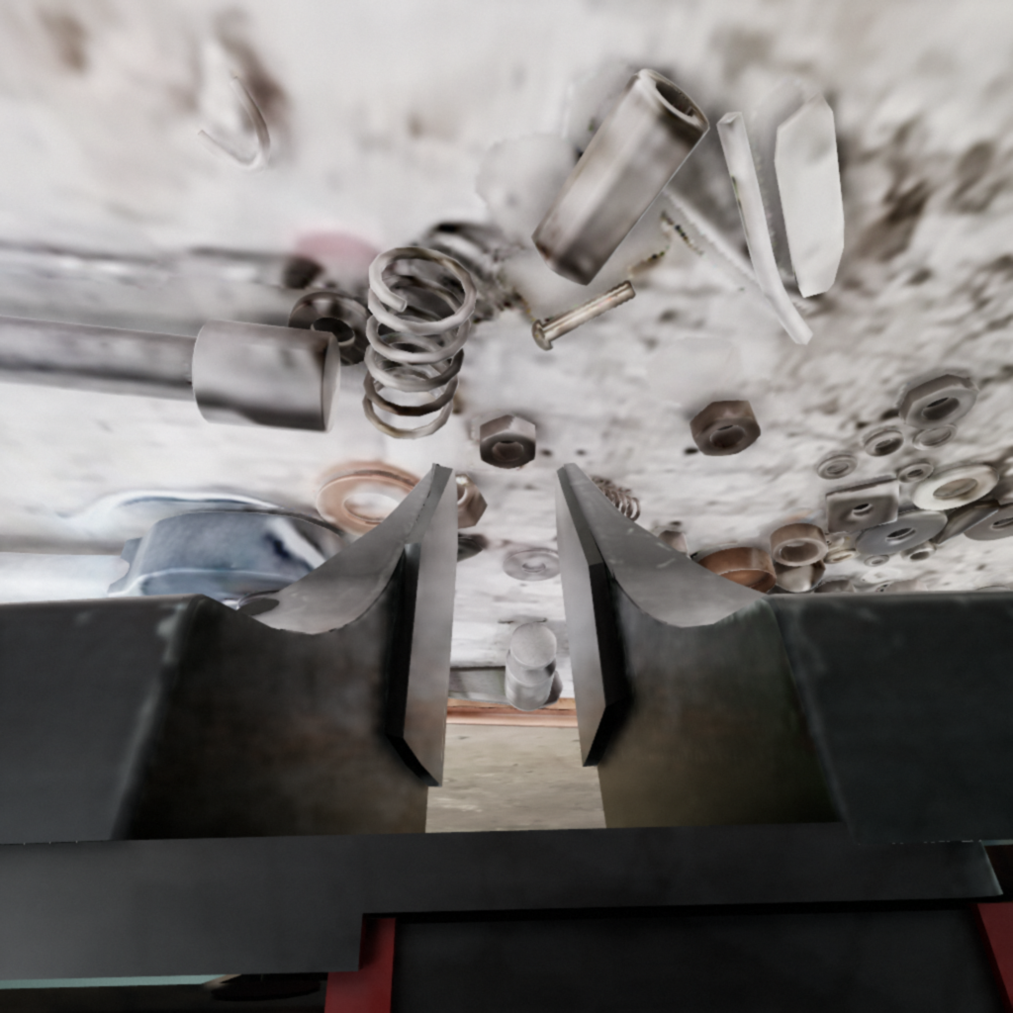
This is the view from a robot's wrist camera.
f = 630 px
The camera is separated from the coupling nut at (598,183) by nine centimetres.
